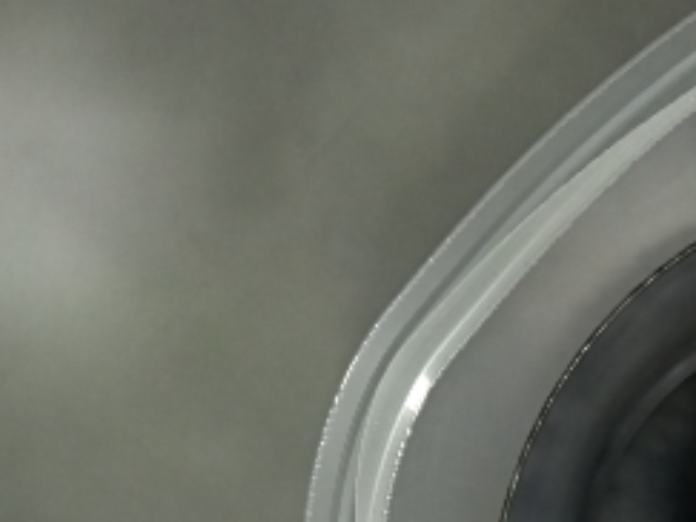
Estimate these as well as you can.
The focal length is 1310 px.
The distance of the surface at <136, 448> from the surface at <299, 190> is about 5 centimetres.
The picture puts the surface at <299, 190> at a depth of 23 centimetres.
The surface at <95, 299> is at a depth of 22 centimetres.
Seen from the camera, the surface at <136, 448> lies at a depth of 22 centimetres.
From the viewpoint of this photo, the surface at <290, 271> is 23 centimetres away.
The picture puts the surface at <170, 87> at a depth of 22 centimetres.
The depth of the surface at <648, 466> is 23 centimetres.
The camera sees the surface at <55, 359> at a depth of 22 centimetres.
